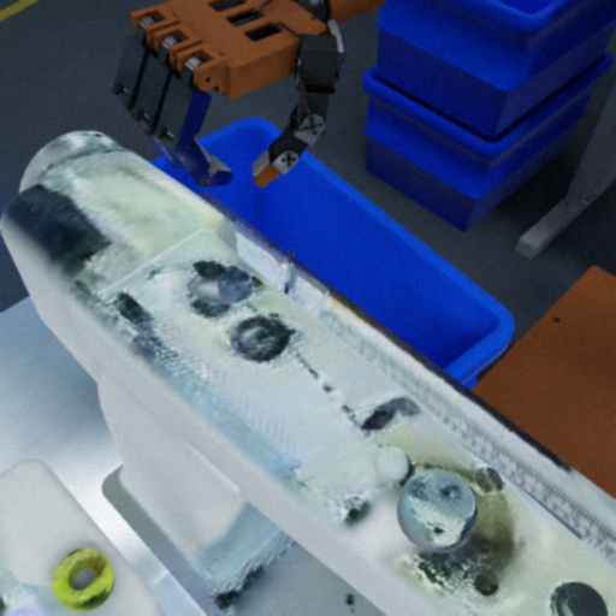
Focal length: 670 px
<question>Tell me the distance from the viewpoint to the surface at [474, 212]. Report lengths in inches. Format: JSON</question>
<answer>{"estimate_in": 67.1}</answer>
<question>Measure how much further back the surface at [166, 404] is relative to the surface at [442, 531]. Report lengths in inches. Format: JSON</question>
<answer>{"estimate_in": 3.0}</answer>
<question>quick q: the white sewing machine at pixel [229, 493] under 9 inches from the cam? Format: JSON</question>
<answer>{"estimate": false}</answer>
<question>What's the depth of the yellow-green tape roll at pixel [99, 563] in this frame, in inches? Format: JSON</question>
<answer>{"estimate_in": 14.8}</answer>
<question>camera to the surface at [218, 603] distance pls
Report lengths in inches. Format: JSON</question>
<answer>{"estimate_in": 19.4}</answer>
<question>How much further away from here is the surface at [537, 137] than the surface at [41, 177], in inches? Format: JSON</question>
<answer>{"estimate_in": 49.3}</answer>
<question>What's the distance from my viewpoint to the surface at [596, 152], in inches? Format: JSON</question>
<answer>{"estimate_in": 64.4}</answer>
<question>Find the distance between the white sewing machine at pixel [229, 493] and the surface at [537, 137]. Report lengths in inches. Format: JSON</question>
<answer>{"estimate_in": 61.3}</answer>
